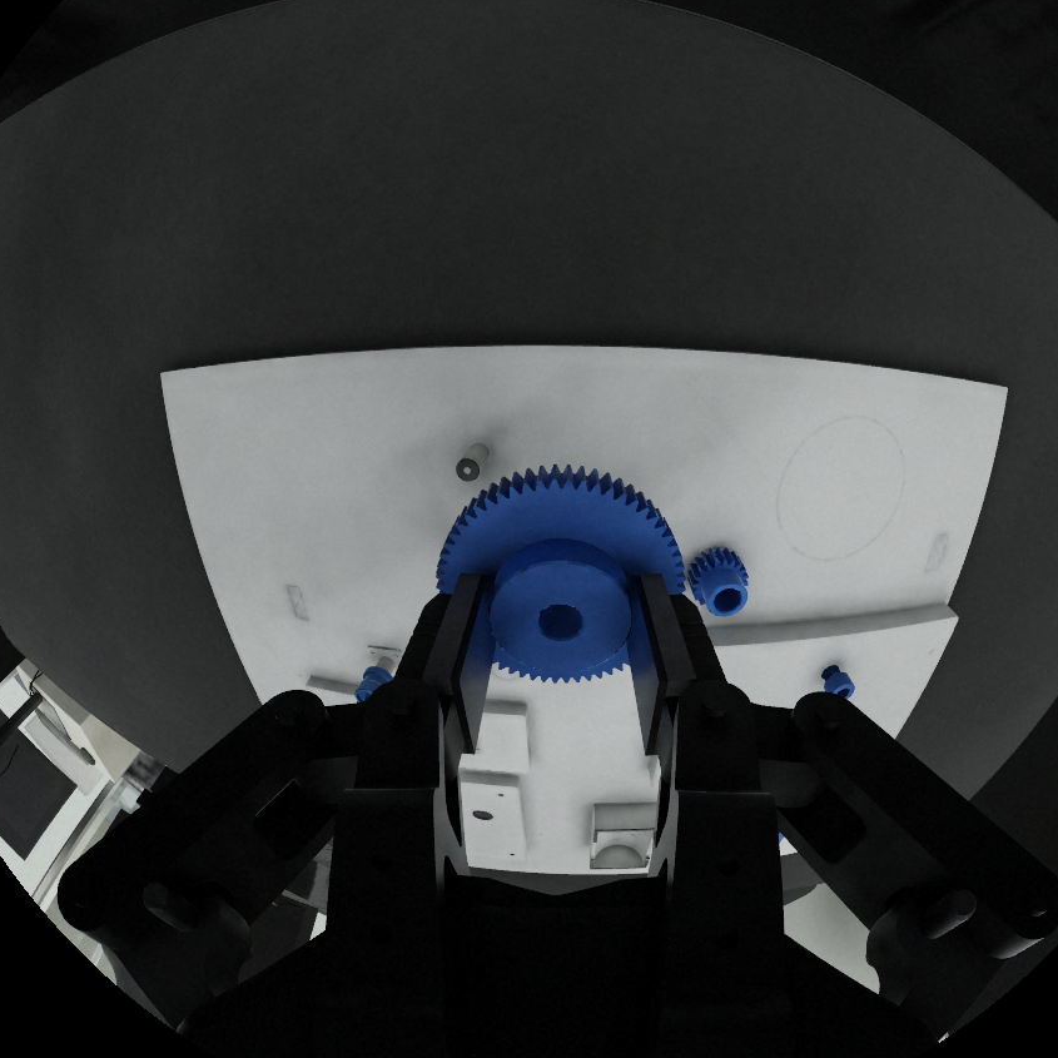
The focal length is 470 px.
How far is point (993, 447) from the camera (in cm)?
15.5
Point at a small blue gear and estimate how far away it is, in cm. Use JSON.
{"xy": [716, 579], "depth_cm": 16.0}
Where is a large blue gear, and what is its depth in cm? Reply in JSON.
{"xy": [546, 586], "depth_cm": 10.1}
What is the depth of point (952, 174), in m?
0.124
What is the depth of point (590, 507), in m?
0.106
